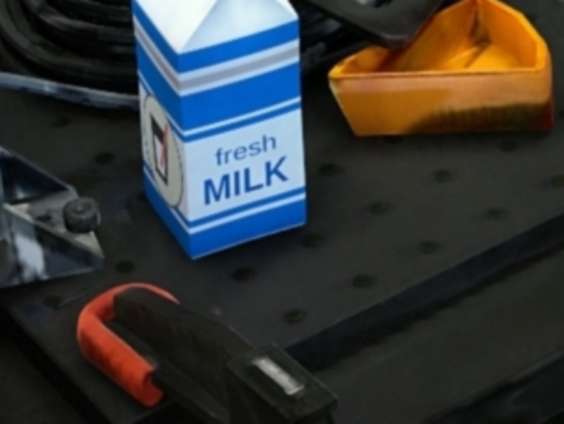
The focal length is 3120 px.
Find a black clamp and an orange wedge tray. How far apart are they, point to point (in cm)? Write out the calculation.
Black clamp: at (150, 332), depth: about 88.3 cm
Orange wedge tray: at (443, 88), depth: about 98.3 cm
Gap across the image: about 10.4 cm
Depth gap = 98.3 - 88.3 = 10.0 cm
Distance = sqrt(gap across the image^2 + depth gap^2) = sqrt(10.4^2 + 10.0^2) = 14.4 cm
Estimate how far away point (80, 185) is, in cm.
97.7
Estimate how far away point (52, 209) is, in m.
0.959
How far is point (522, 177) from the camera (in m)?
0.972
